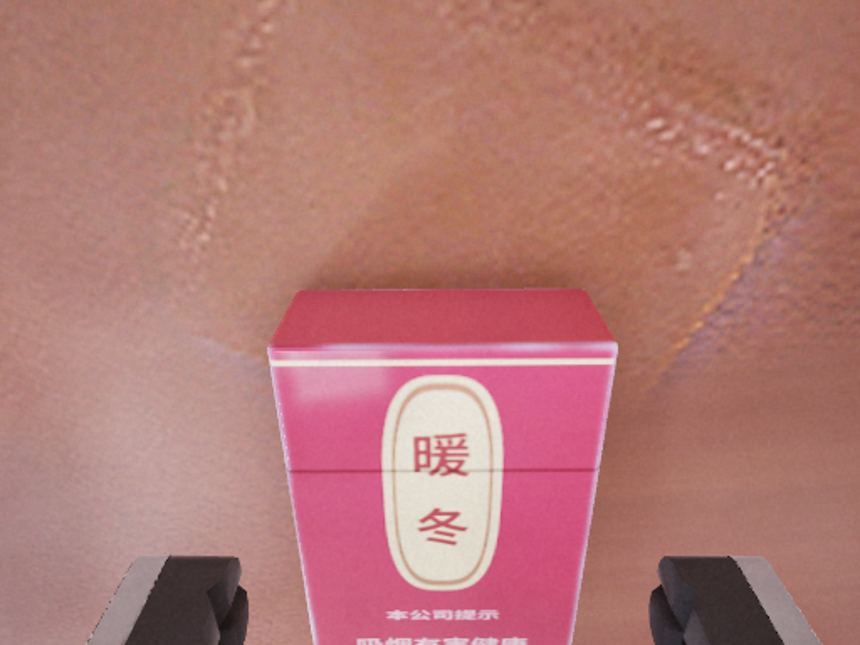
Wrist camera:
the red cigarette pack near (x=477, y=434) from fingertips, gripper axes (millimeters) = right 5, up 18 and forward 13
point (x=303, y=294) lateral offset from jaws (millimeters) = left 27
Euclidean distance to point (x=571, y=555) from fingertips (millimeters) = 29
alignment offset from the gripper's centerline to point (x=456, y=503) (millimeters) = right 2 and up 3
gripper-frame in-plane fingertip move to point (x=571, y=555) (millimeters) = right 24 and down 10
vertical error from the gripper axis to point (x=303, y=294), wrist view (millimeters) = up 35
